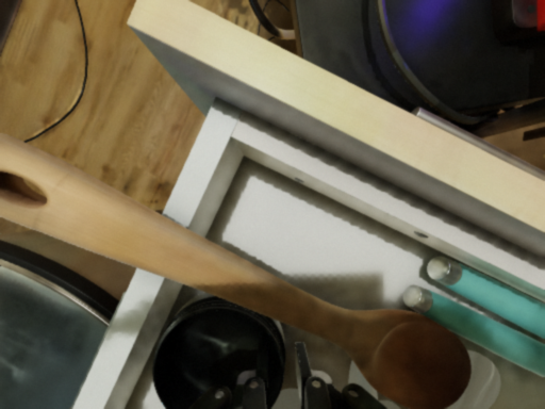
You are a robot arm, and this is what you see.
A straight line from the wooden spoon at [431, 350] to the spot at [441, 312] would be 4 cm long.
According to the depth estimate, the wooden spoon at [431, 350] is 16 cm from the camera.
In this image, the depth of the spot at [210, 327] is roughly 17 cm.
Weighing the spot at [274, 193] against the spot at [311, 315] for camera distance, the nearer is the spot at [311, 315].
